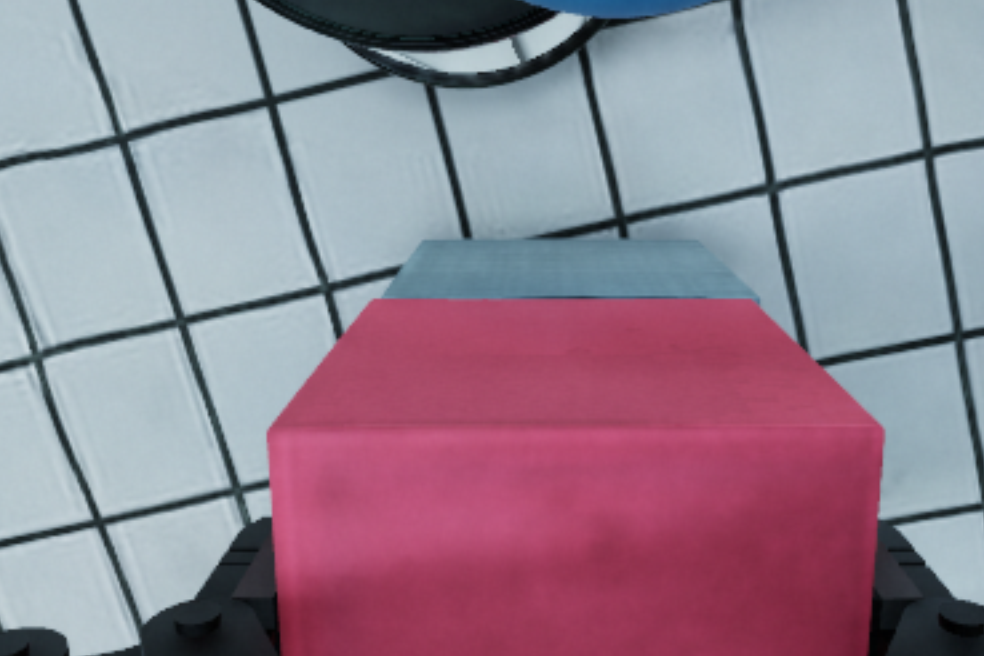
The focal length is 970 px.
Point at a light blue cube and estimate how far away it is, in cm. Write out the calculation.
Location: (561, 268)
Edges: (403, 266), (733, 273)
Size in the image = √((733 - 403)² + (273 - 266)²) = 330 px
Actual size ≈ 7.0 cm
Depth = focal length · actual size / size in the image = 970 · 7.0 / 330 = 20.6 cm
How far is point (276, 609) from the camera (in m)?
0.115
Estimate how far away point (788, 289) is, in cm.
24.8
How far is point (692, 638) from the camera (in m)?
0.115
